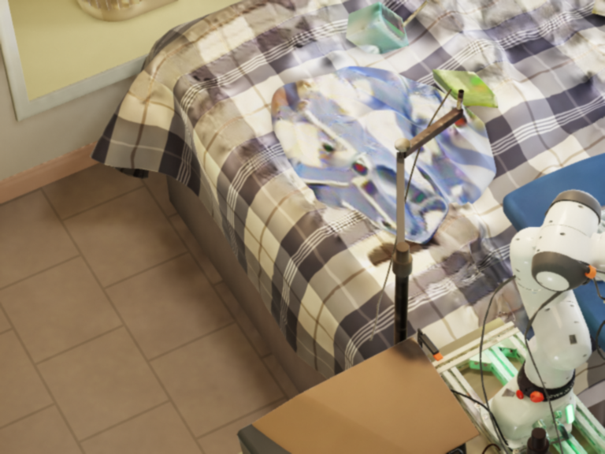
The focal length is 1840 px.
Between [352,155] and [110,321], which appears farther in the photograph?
[110,321]

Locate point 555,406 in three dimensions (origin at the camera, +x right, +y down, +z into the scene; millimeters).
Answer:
(574, 406, 4163)

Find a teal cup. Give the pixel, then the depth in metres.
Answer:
[373, 35], 5.171 metres

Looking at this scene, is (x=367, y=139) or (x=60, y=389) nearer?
(x=367, y=139)

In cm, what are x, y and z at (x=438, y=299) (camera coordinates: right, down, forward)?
(34.3, 18.2, 463.5)

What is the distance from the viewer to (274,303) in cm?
503.6

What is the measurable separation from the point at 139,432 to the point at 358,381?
4.299 ft

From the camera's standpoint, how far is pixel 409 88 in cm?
505.7

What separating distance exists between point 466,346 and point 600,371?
61.9 centimetres

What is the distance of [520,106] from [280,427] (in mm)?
1340

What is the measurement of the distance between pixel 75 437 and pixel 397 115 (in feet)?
4.34

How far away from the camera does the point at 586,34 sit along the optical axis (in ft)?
17.12

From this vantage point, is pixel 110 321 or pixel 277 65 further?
pixel 110 321

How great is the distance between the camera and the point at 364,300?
4.67 metres

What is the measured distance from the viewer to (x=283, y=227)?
15.950ft

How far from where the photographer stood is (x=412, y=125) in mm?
4967

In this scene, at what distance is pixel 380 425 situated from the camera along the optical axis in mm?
4083

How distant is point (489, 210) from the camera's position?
4.85m
